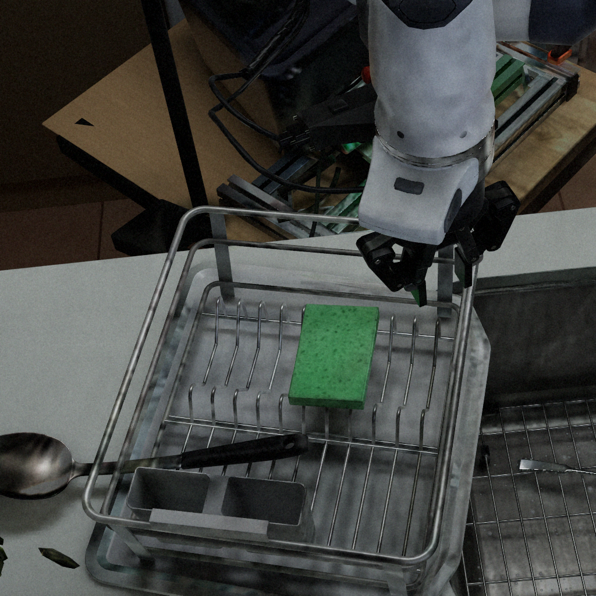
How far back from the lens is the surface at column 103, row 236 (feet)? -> About 8.7 ft.
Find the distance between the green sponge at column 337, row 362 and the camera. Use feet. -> About 3.8 ft.
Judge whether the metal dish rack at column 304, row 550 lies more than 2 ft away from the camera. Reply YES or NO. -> YES.
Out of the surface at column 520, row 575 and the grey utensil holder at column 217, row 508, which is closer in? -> The grey utensil holder at column 217, row 508.
